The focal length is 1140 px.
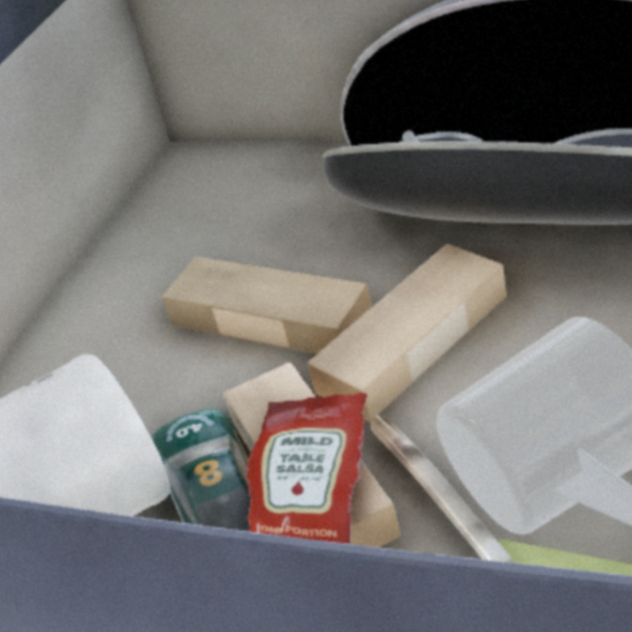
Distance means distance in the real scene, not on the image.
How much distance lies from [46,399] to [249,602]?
144 mm

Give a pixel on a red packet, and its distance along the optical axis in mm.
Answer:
(308, 458), 338 mm

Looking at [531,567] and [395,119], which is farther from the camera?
[395,119]

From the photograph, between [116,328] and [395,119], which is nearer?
[116,328]

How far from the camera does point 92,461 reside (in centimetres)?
33.0

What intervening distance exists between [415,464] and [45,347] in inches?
6.61

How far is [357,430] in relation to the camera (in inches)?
13.60

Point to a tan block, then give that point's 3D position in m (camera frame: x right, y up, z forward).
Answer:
(239, 308), at (-0.027, 0.003, 0.410)

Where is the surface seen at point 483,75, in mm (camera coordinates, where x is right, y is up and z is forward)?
(67, 96, 461)

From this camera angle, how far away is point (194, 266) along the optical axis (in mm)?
435

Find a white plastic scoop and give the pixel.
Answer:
(588, 393)

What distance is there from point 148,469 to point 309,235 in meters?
0.155

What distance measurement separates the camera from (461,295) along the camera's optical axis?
1.285ft

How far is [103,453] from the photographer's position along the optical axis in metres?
0.331

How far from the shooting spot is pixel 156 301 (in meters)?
0.448

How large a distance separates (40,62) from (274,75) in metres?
0.106

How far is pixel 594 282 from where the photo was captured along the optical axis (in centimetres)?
40.6

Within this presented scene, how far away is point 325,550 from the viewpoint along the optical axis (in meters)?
0.191

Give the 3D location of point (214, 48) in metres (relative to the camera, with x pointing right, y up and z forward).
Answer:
(-0.045, 0.118, 0.502)

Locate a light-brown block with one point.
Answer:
(398, 331)
